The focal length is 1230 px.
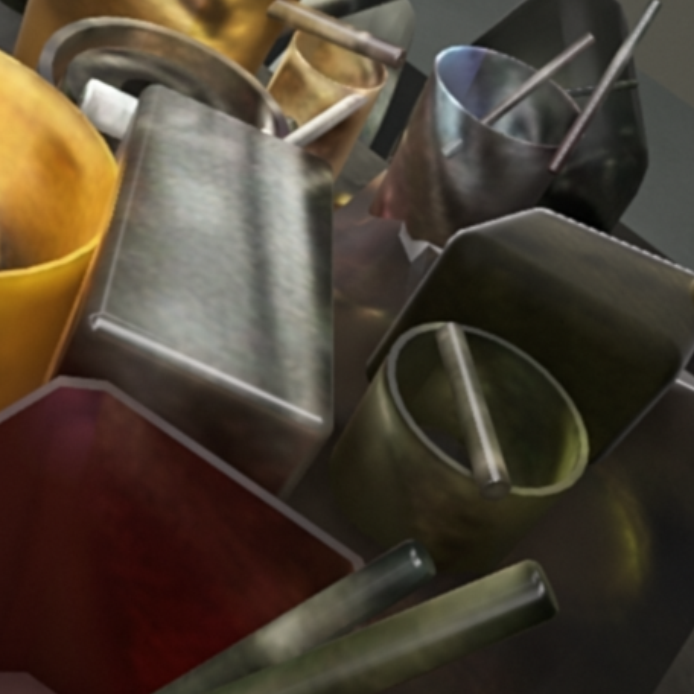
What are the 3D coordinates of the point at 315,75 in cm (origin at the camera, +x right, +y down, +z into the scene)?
(-0.8, -6.9, 30.9)

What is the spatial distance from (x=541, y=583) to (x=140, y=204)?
0.321ft

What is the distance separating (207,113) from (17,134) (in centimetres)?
3.9

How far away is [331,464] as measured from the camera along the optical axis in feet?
0.847

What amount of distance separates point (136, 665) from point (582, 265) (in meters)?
0.128

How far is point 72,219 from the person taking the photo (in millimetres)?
238

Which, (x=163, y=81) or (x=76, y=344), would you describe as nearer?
(x=76, y=344)

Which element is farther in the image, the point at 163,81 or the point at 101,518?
the point at 163,81

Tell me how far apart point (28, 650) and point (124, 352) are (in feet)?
0.236

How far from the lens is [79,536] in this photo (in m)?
0.208

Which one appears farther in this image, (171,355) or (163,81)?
(163,81)

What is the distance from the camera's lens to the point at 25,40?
1.113 feet

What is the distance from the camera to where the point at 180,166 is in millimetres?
226

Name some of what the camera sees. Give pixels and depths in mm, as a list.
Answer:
- rod [454, 358]: 246 mm

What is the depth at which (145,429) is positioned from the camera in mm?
191

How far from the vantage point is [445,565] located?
24.5 centimetres

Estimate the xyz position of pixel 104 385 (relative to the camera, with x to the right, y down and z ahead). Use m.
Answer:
(-0.038, 0.006, 0.191)

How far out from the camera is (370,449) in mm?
241
